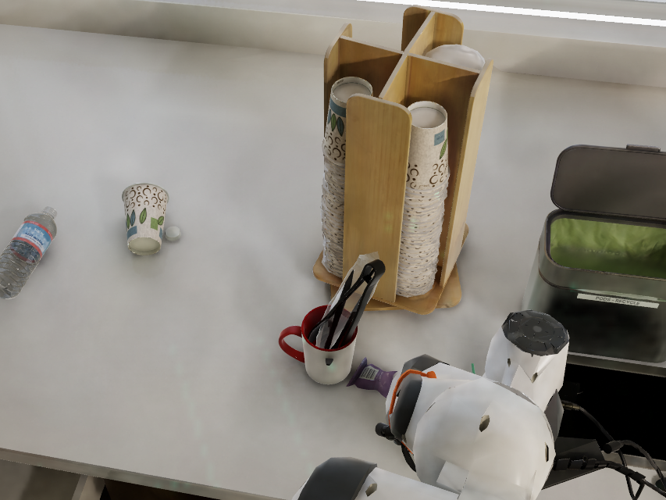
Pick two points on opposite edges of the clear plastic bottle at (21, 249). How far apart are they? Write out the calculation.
Physical size ≈ 6.2 cm
Edges: (9, 242), (38, 261)
Apparent size = √((38 − 9)² + (261 − 242)²) = 35 px
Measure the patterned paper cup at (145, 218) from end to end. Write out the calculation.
Physical size ≈ 13.3 cm
Edges: (145, 182), (145, 255)
Apparent size = 255 − 182 = 73 px
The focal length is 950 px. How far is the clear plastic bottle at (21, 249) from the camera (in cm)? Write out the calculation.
Depth = focal length × physical size ÷ apparent size = 950 × 6.2 ÷ 35 = 168.3 cm
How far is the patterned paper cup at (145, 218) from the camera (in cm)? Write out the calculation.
Depth = focal length × physical size ÷ apparent size = 950 × 13.3 ÷ 73 = 173.1 cm
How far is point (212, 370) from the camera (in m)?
1.58
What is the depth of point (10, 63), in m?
2.12
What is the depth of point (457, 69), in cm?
133.2
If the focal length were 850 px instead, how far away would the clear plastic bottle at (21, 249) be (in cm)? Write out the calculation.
Depth = focal length × physical size ÷ apparent size = 850 × 6.2 ÷ 35 = 150.6 cm
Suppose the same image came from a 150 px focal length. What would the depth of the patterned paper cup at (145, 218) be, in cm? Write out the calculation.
Depth = focal length × physical size ÷ apparent size = 150 × 13.3 ÷ 73 = 27.3 cm
